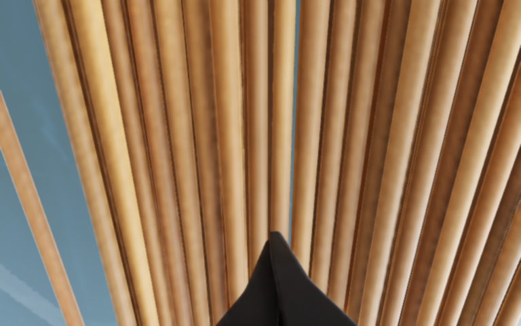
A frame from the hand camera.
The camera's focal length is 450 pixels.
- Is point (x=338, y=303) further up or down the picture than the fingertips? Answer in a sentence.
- In the picture, point (x=338, y=303) appears further down.
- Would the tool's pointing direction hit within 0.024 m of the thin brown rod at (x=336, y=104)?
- no
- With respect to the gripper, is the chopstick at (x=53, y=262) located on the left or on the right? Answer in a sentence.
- Horizontally, the chopstick at (x=53, y=262) is offset from the gripper to the left.
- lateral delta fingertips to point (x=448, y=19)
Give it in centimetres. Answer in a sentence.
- Compared with the fingertips, point (x=448, y=19) sits off to the side by 4.5 cm to the right.
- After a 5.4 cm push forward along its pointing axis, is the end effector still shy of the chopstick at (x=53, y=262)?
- no
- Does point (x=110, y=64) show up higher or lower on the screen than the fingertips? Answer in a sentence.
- In the picture, point (x=110, y=64) appears higher than the fingertips.
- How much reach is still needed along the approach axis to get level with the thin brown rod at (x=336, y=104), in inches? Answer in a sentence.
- Counting only the direction the gripper points, the thin brown rod at (x=336, y=104) is ahead of the jaw tips by 0.9 in.
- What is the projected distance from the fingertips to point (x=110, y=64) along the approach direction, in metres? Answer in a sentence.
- Measured along the approach axis, the fingertips are short of point (x=110, y=64) by 0.017 m.
